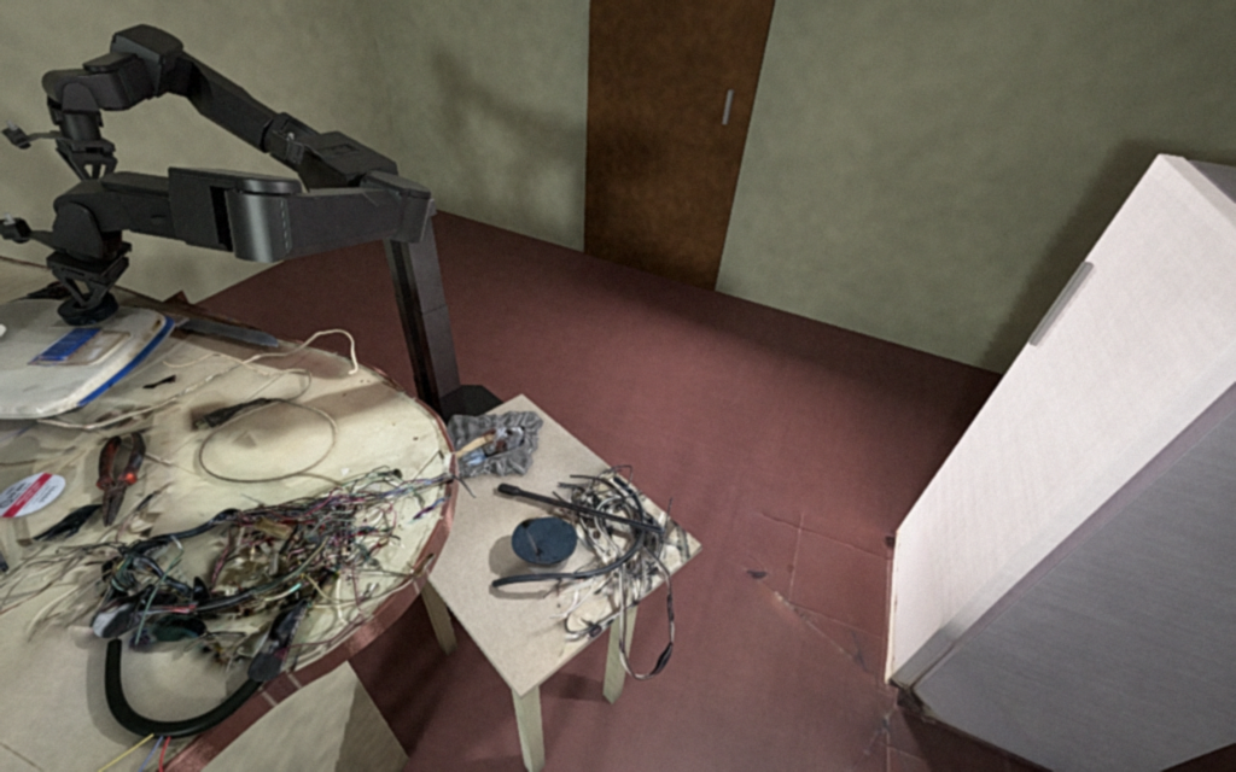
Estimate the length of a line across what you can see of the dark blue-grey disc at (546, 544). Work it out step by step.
Real size: about 11.4 cm
Edge pixels: (512, 547), (576, 543)
Size in the image = sqrt((576 - 512)^2 + (547 - 543)^2) = 64 px
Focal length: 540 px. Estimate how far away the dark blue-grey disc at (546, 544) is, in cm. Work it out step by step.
Depth = focal length * real size / size in the image = 540 * 11.4 / 64 = 96.2 cm
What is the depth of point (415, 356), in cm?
160.2
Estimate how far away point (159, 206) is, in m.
0.757
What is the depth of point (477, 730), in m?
1.502
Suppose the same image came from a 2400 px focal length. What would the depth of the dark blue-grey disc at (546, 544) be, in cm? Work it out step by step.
Depth = focal length * real size / size in the image = 2400 * 11.4 / 64 = 427.5 cm
